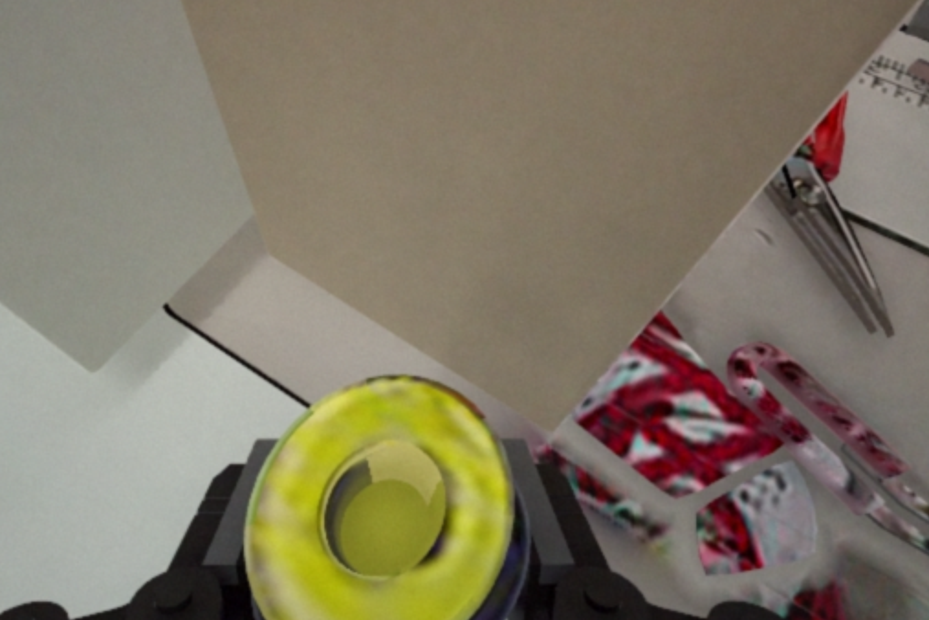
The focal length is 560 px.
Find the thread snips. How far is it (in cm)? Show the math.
Pixel: (750, 354)
Endpoints: (833, 493), (884, 439)
Apparent span = √((884 - 833)² + (493 - 439)²) = 74 px
True span ≈ 2.4 cm
Depth = focal length · true span / apparent span = 560 · 2.4 / 74 = 18.2 cm
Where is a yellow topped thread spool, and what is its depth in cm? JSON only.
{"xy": [376, 523], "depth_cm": 9.3}
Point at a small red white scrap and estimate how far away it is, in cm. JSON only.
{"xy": [777, 518], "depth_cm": 17.2}
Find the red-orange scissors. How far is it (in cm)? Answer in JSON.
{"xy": [816, 213], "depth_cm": 21.0}
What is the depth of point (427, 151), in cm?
11.1
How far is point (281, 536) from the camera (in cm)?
6.7
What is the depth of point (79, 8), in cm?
10.4
